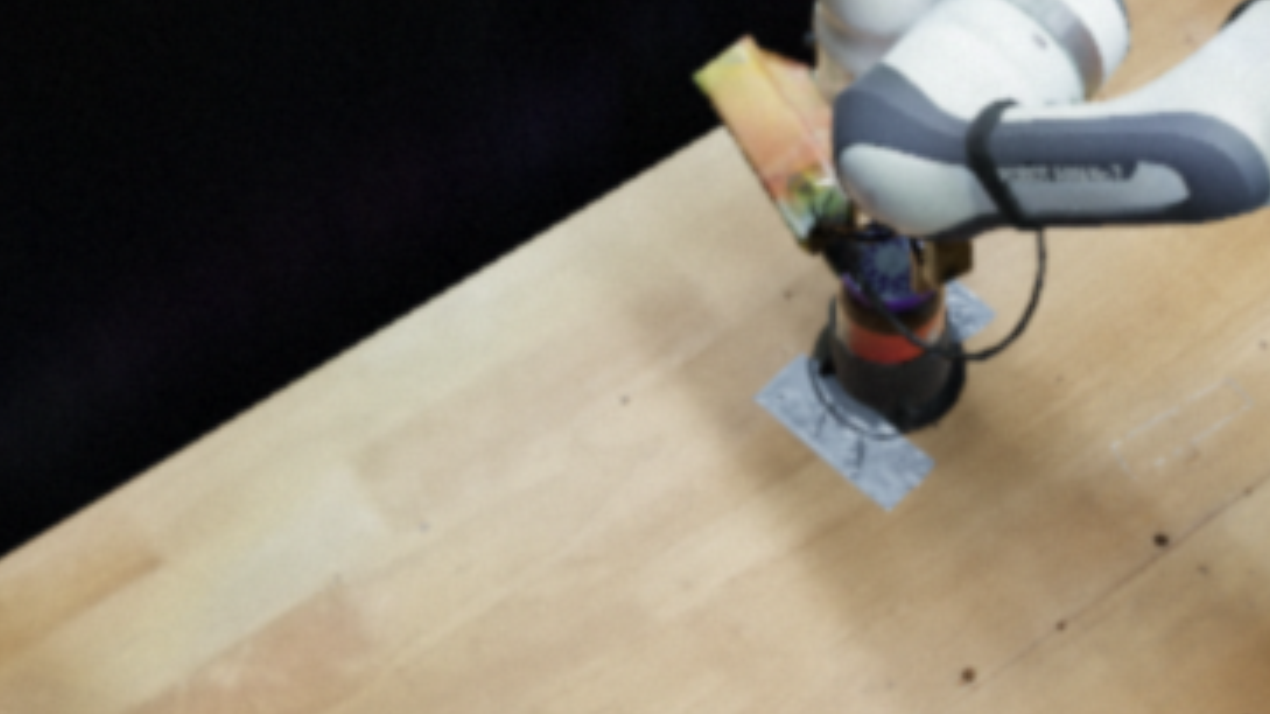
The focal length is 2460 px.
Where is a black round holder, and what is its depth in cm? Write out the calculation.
Location: (935, 379)
Edge pixels: (819, 339), (951, 406)
Size in pixels = sqrt((951 - 819)^2 + (406 - 339)^2) = 148 px
Actual size ≈ 10.4 cm
Distance = focal length * actual size / size in pixels = 2460 * 10.4 / 148 = 172.9 cm
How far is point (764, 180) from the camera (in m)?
1.385
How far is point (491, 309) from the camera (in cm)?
173.3
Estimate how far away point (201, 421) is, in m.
2.148
